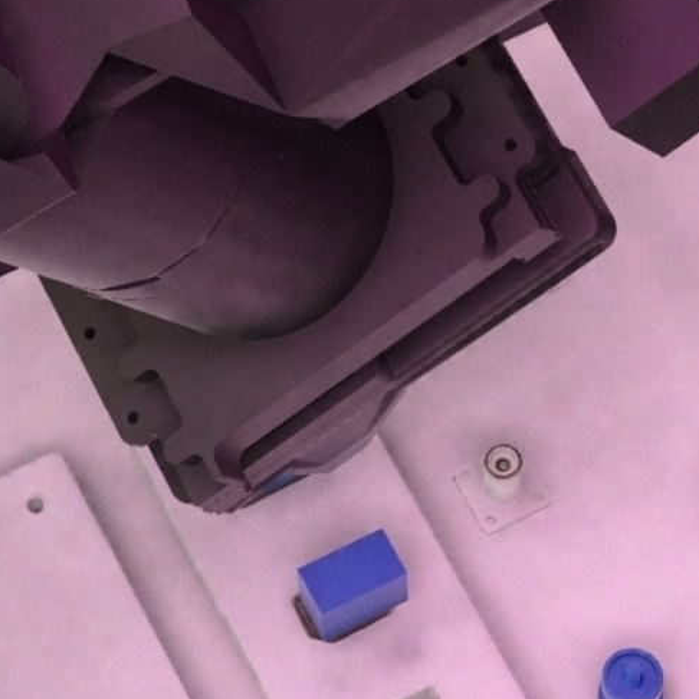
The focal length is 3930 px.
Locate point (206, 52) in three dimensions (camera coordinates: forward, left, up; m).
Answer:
(0.626, 0.023, 0.047)

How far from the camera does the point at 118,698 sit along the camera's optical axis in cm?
86.3

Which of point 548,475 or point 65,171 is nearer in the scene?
point 65,171

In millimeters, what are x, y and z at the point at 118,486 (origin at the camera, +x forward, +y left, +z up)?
(893, 53, -31)

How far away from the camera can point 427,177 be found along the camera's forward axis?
73.3 cm

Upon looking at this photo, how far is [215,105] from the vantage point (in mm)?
674

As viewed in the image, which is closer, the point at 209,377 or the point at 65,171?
the point at 65,171

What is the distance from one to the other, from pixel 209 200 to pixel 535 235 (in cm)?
7.7

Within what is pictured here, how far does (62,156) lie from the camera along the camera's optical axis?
626 millimetres

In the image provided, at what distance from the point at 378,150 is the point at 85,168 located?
10.0 centimetres

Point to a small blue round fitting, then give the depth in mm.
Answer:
(627,668), 850 mm

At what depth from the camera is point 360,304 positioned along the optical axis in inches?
28.94

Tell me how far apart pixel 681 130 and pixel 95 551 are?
0.230 m

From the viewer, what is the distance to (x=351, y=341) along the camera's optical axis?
73.5cm

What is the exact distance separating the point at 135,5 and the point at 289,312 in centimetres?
12.1

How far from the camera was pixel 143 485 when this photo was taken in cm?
89.3

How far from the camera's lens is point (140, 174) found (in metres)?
0.659

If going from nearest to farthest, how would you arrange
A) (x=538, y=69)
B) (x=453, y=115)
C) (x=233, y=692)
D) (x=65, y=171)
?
1. (x=65, y=171)
2. (x=453, y=115)
3. (x=233, y=692)
4. (x=538, y=69)

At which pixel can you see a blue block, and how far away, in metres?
[348, 597], 0.853 metres
